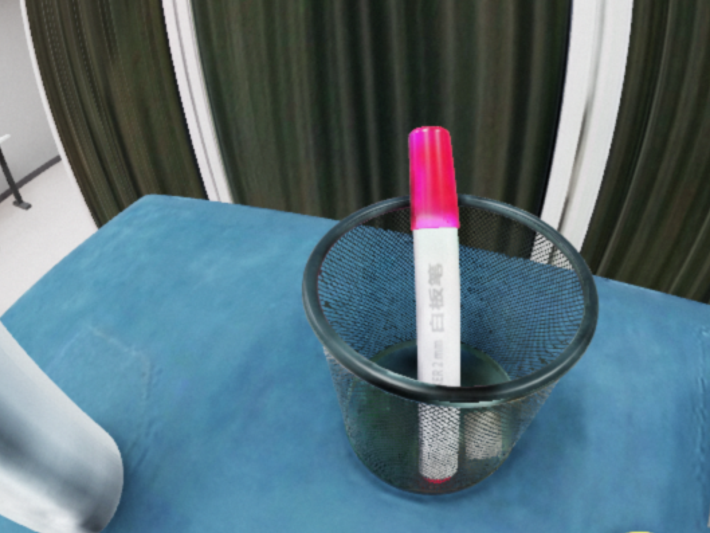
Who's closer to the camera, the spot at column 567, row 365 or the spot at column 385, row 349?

It's the spot at column 567, row 365.

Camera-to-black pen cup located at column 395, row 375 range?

I'd say 7.7 cm.

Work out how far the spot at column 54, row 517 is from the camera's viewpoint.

Somewhere near 9.1 cm.

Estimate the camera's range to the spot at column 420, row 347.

Its depth is about 12.7 cm.

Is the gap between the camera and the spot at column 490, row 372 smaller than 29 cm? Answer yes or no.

Yes

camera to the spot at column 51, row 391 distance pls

I'd say 11.3 cm.

